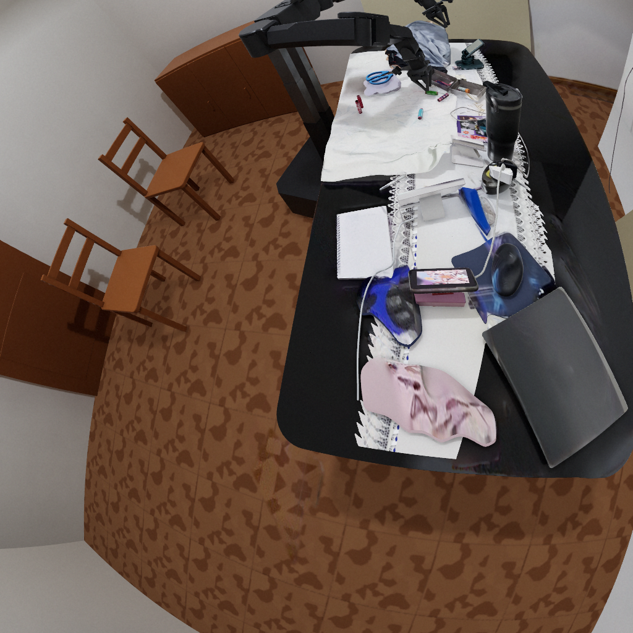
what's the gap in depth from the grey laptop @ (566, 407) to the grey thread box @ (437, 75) The grey thread box @ (437, 75) is 15.7 inches farther back.
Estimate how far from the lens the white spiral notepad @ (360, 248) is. It's about 31.5 inches away.
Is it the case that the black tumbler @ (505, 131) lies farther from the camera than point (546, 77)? no
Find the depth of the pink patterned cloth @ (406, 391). Its depth is about 25.2 inches.
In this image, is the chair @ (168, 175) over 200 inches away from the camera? no
